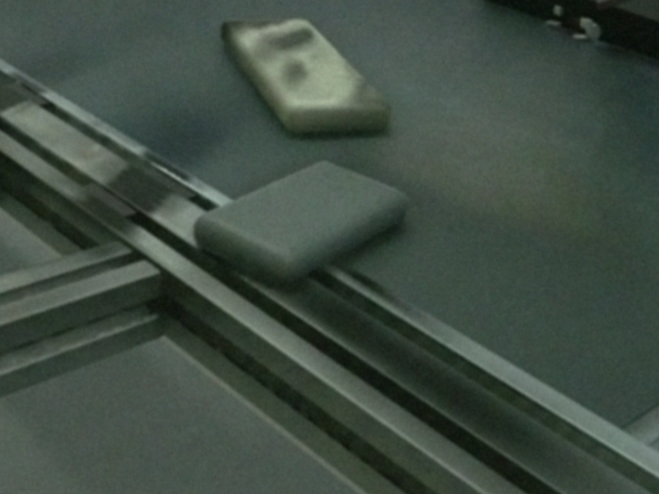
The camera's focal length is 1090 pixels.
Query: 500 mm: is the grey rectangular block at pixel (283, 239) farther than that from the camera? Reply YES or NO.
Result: NO
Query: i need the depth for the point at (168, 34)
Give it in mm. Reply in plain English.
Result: The photo places the point at (168, 34) at a depth of 637 mm.
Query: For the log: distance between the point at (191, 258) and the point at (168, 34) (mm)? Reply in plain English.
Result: From the point at (191, 258) to the point at (168, 34) it is 254 mm.
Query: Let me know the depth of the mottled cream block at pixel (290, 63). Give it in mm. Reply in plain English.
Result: In camera coordinates, the mottled cream block at pixel (290, 63) has a depth of 570 mm.
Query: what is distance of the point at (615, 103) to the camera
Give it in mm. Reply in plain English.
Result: In this image, the depth of the point at (615, 103) is roughly 608 mm.
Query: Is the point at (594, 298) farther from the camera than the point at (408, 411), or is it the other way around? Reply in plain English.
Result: Depth comparison of the point at (594, 298) and the point at (408, 411): the farther is the point at (594, 298).
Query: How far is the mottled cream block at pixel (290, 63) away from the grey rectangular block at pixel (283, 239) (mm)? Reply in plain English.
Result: Measured in 3D, the distance from the mottled cream block at pixel (290, 63) to the grey rectangular block at pixel (283, 239) is 196 mm.
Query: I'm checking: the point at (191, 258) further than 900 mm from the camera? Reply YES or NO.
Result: NO
